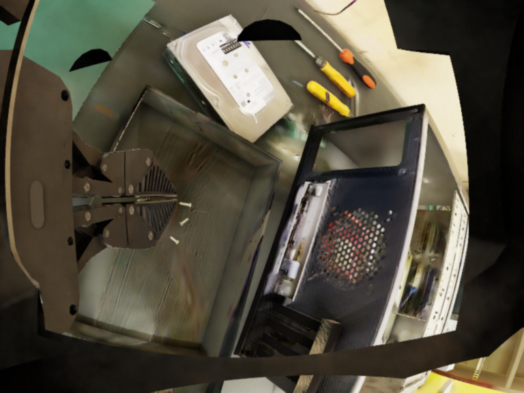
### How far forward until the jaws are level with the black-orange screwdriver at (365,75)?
Approximately 0.250 metres.

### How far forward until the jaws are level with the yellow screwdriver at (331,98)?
Approximately 0.190 metres.

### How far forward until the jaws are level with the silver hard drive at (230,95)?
Approximately 0.072 metres.

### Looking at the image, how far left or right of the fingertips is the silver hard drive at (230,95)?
Right: 0.042 metres.

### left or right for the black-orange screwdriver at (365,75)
Right.

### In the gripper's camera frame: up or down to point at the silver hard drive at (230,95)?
Up.

